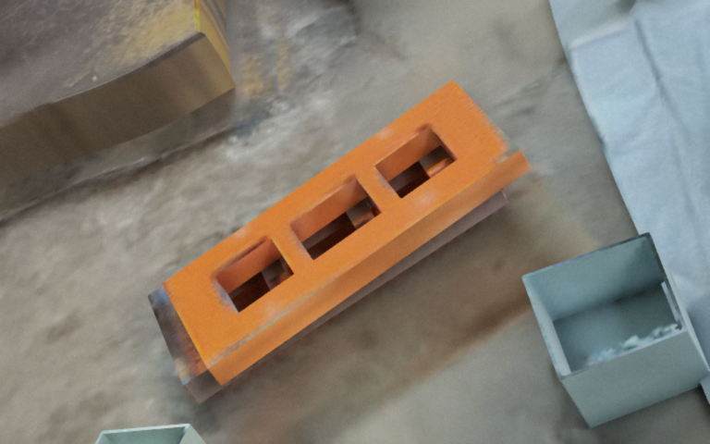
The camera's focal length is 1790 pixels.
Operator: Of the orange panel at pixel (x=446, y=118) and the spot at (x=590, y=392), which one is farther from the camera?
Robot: orange panel at pixel (x=446, y=118)
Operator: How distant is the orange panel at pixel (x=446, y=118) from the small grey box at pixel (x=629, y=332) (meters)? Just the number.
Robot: 0.162
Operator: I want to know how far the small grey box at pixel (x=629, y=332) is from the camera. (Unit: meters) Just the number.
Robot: 0.790
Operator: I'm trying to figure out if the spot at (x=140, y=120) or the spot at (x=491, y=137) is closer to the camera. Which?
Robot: spot at (x=491, y=137)
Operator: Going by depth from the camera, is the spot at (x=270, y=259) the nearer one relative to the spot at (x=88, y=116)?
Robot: Yep
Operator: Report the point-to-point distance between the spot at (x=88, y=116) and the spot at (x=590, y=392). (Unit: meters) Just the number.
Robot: 0.454
